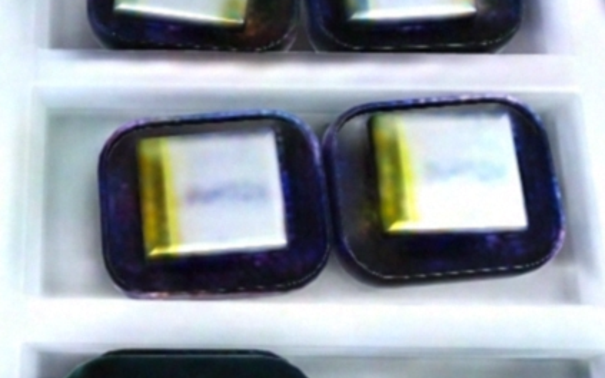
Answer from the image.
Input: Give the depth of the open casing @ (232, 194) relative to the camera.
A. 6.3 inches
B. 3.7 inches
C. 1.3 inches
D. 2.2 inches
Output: A.
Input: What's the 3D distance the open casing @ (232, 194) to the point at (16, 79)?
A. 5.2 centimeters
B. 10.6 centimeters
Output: A.
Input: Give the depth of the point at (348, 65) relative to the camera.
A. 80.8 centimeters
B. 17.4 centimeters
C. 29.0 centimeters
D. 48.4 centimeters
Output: B.
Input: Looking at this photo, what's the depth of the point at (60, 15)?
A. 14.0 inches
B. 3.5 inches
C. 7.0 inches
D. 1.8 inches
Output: C.
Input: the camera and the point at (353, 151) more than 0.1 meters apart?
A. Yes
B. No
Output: A.
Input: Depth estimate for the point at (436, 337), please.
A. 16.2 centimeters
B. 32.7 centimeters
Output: A.
